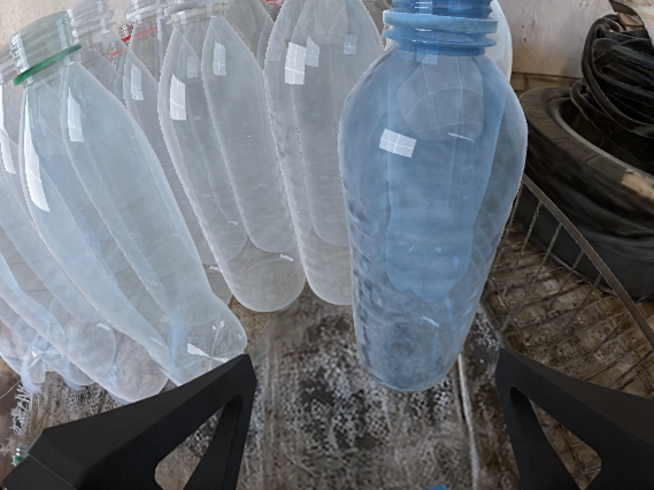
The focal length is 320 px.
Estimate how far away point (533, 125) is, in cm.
24.9
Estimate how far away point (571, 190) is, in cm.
22.5
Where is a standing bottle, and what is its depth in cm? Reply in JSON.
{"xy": [116, 257], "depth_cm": 8.6}
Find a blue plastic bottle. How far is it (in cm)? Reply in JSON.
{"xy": [407, 186], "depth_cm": 7.8}
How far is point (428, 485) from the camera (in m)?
0.13
